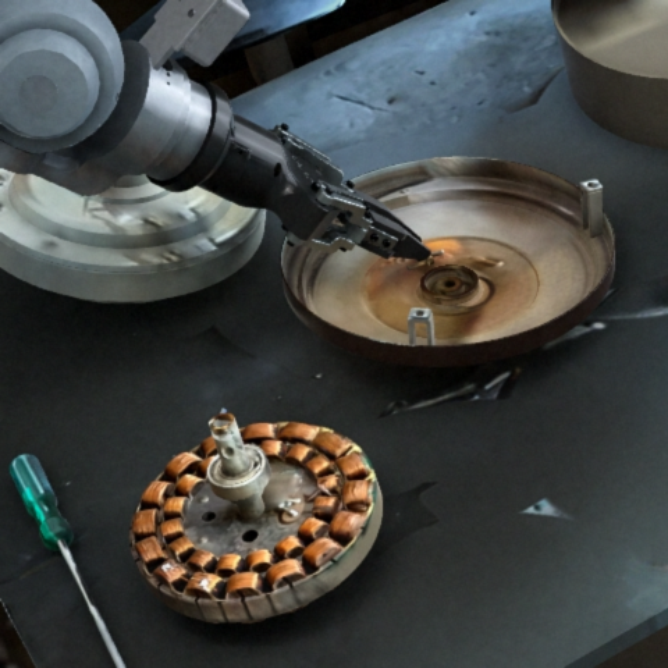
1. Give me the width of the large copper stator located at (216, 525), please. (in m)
0.14
